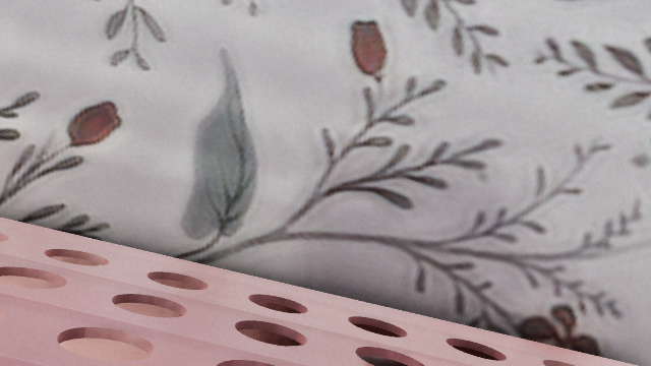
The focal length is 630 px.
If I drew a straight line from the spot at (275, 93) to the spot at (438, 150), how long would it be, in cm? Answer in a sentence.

In the real scene, the spot at (275, 93) and the spot at (438, 150) are separated by 3.1 centimeters, point to point.

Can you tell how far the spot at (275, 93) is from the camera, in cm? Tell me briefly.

The depth of the spot at (275, 93) is 11.2 centimeters.

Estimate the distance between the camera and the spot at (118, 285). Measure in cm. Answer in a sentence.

Relative to the camera, the spot at (118, 285) sits at a depth of 8.2 centimeters.

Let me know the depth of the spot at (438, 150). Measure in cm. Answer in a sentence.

From the look of it, the spot at (438, 150) is 11.3 centimeters from the camera.

